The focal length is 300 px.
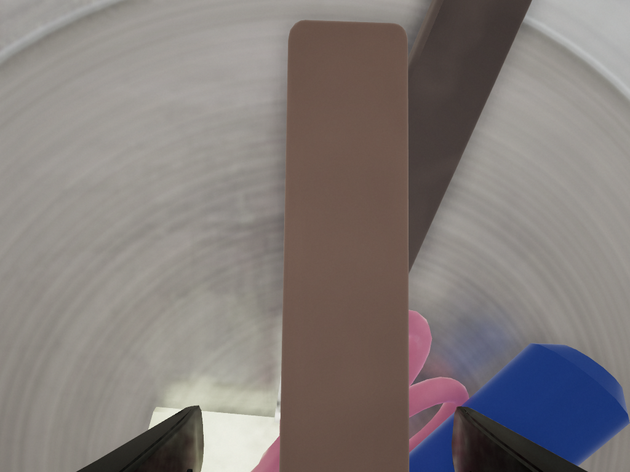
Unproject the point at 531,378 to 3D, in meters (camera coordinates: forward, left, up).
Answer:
(0.088, -0.063, -0.042)

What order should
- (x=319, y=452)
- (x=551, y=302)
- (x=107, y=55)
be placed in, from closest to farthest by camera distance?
(x=319, y=452) → (x=107, y=55) → (x=551, y=302)

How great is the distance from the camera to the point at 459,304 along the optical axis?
0.11 meters

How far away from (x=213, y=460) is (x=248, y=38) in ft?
0.44

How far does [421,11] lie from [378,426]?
0.385ft

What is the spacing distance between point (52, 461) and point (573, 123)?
0.693ft

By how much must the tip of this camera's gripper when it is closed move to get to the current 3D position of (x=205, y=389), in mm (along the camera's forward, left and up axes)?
(34, 40, -7)

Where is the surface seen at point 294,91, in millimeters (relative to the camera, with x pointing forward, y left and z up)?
(66, 5, 32)

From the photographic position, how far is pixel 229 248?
3.88 inches

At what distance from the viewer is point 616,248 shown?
0.369 ft

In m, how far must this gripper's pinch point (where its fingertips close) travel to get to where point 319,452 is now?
0.008

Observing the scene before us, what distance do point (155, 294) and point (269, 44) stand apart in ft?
0.28

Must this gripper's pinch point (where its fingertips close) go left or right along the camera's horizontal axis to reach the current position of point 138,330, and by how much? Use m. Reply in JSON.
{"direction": "left", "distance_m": 0.060}

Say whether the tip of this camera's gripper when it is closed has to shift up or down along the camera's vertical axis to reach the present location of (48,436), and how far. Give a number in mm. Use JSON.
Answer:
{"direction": "down", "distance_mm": 20}

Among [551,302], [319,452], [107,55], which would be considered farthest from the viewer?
[551,302]

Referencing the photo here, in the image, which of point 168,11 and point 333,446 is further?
point 168,11

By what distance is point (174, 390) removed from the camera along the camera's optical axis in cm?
10.2

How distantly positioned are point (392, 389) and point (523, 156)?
0.302 feet

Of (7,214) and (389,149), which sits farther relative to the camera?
(7,214)

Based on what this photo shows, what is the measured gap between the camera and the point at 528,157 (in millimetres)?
105

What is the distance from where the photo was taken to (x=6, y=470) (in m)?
0.10

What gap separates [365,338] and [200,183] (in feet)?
0.22

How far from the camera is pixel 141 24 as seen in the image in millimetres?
89

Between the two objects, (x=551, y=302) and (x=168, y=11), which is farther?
(x=551, y=302)

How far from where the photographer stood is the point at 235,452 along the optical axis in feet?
0.33

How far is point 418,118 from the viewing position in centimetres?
8.3

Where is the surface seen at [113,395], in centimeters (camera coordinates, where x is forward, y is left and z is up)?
(10.0, 6.7, -5.3)
